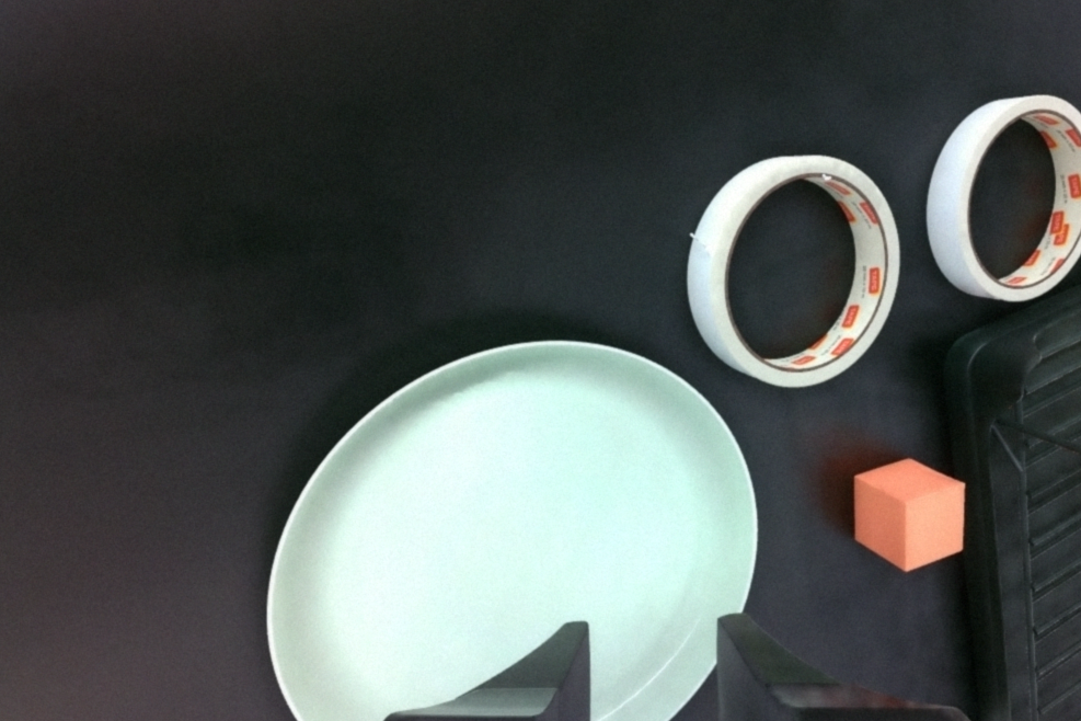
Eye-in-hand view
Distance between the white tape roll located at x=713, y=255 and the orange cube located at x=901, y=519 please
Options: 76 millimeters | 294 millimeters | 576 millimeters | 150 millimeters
150 millimeters
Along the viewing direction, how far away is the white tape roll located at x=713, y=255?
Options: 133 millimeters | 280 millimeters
280 millimeters
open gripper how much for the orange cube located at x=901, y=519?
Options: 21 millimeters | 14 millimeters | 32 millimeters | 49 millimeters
49 millimeters
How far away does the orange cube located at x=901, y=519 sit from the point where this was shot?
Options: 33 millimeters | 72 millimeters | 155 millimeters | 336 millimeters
336 millimeters
